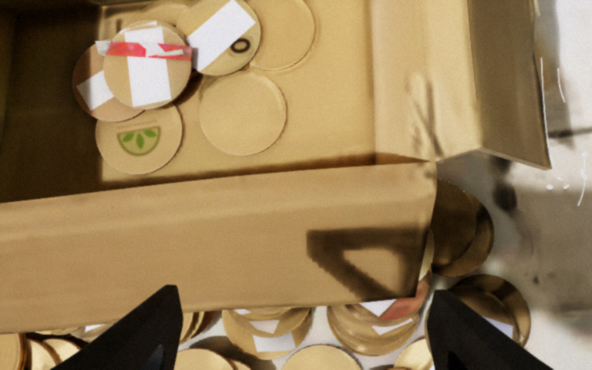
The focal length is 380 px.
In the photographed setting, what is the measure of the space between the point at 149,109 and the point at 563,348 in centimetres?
29.8

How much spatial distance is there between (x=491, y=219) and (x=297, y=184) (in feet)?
0.533

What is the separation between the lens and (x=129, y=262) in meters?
0.158

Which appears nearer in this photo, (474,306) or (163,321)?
(163,321)

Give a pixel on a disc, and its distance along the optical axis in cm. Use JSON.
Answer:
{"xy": [283, 328], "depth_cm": 23.2}

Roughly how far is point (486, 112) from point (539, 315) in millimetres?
171

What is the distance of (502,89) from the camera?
148 millimetres

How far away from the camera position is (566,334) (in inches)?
9.43

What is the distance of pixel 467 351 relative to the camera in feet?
0.267

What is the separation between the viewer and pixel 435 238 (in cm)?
24.1

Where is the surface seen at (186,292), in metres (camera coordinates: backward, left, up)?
(-0.175, 0.050, -0.049)

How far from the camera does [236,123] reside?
0.804 ft

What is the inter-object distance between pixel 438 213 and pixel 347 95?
0.311 ft

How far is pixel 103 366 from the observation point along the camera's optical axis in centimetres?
6.6

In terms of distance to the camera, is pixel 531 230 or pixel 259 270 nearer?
pixel 259 270

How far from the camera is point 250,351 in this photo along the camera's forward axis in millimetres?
237

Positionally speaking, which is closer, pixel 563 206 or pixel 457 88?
pixel 457 88

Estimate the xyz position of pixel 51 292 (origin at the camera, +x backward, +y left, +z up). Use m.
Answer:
(-0.165, 0.105, -0.046)
